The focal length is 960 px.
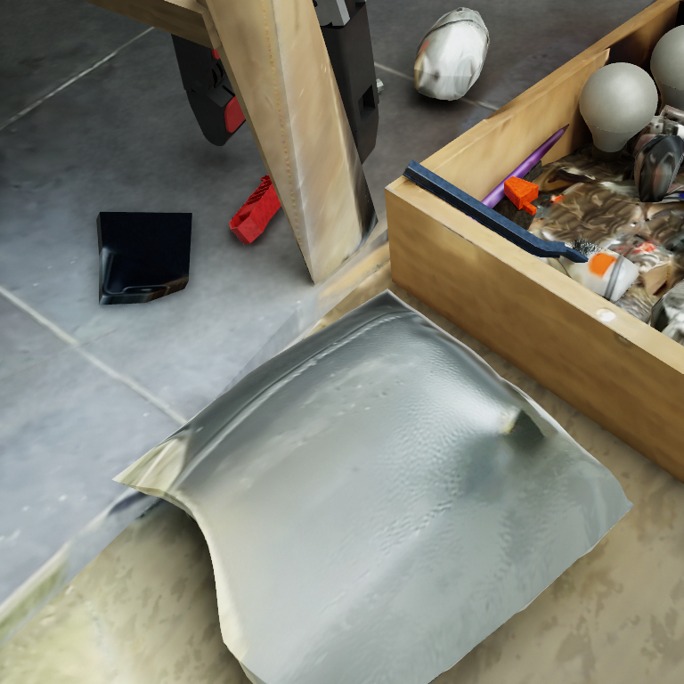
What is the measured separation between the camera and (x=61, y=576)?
2.073ft

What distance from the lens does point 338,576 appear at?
544 millimetres

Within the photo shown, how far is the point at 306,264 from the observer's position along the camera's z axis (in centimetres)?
74.2

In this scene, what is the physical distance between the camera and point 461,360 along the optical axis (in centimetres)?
62.0

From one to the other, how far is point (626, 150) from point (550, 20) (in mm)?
207

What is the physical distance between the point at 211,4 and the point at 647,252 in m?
0.381

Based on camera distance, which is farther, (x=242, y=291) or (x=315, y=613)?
(x=242, y=291)

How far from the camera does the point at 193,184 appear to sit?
2.823 ft

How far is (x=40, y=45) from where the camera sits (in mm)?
1039

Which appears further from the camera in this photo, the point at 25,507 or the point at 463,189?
the point at 463,189

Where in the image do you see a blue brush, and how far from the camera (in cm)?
(449, 194), 70.4 cm

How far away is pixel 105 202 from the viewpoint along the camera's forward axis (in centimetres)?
85.6

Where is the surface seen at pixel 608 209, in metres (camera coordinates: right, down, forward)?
(0.218, -0.108, 0.783)

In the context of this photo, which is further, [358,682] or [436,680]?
[436,680]

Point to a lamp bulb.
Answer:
(619, 92)

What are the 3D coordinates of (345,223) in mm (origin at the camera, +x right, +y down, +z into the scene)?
(2, -92, 746)

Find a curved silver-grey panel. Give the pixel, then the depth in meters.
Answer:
(383,443), 0.574 meters

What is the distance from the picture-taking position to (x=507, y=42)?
0.958m

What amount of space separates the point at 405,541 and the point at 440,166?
11.89 inches

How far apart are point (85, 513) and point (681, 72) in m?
0.584
